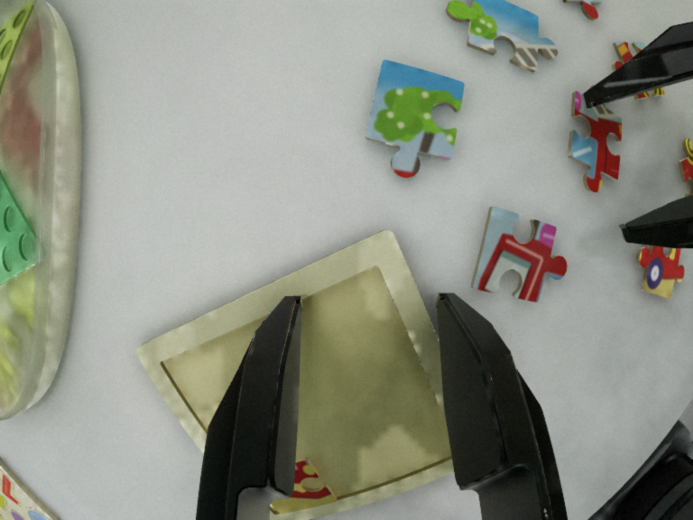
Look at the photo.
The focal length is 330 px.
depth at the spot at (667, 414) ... 0.128 metres
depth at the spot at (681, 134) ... 0.103 metres
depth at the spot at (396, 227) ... 0.109 metres
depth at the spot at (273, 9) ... 0.096 metres
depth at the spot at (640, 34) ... 0.095 metres
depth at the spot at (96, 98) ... 0.098 metres
